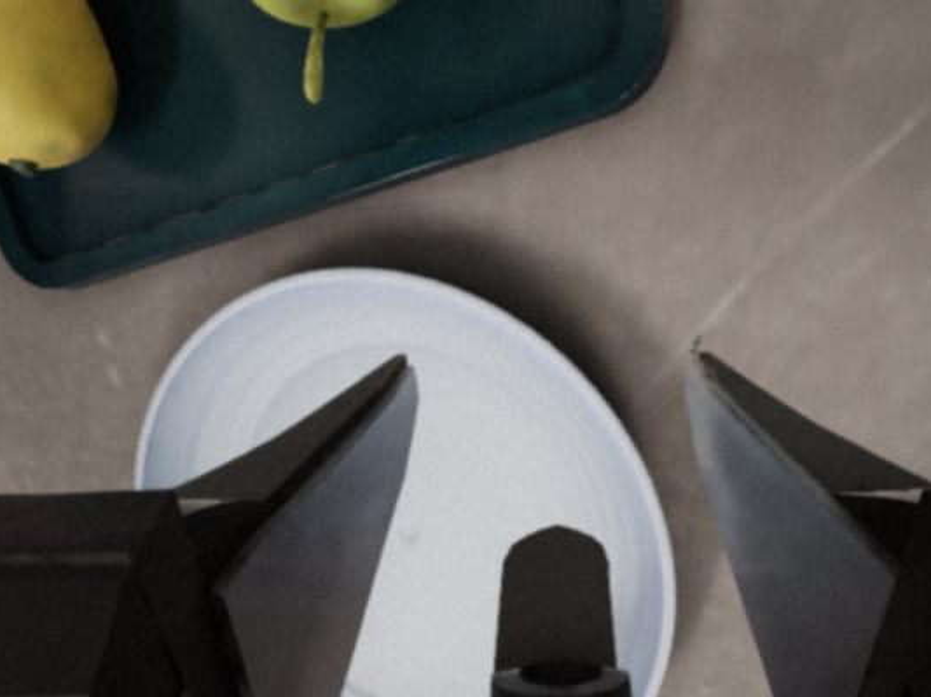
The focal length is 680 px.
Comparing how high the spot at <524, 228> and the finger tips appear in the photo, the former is higher.
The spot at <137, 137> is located 0.202 m from the end effector's fingertips.
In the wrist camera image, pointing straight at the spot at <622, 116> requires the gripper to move up.
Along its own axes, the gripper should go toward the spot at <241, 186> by 0.106 m left and 0.005 m up.
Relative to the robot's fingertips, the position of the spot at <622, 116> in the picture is higher.
